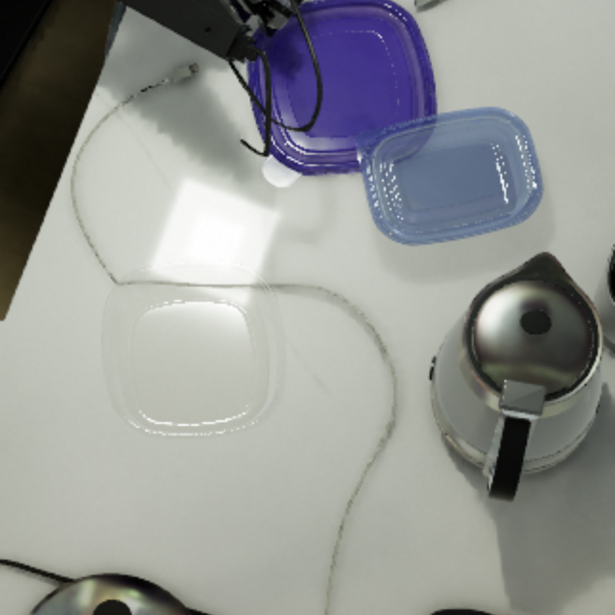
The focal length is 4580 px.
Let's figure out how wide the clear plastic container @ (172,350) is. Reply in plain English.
That'd be about 0.6 ft.
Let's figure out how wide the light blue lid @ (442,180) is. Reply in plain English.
That'd be about 0.5 ft.
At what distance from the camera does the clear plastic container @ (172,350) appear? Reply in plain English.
14.1 ft.
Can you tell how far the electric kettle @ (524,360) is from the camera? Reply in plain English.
Roughly 13.3 ft from the viewpoint.
